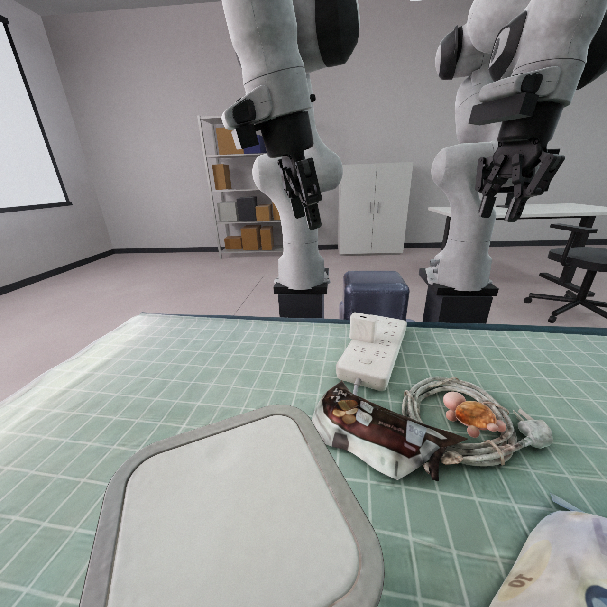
The z-distance from the camera to the brown snack bag at <356, 426> is 37.9 centimetres.
The picture puts the grey coiled power cord at <539, 432> at a depth of 36.3 centimetres.
The surface at <606, 422> is at a depth of 40.2 centimetres.
The distance from the camera to the surface at <263, 373> is 52.9 centimetres.
Taking depth into account, the white power strip at <372, 372> and the grey coiled power cord at <539, 432> are 22.5 centimetres apart.
The white charger at <360, 326> lies at roughly 55.1 centimetres from the camera.
A string stretched from the brown snack bag at <356, 426> to the surface at <606, 422> would measure 36.5 centimetres.
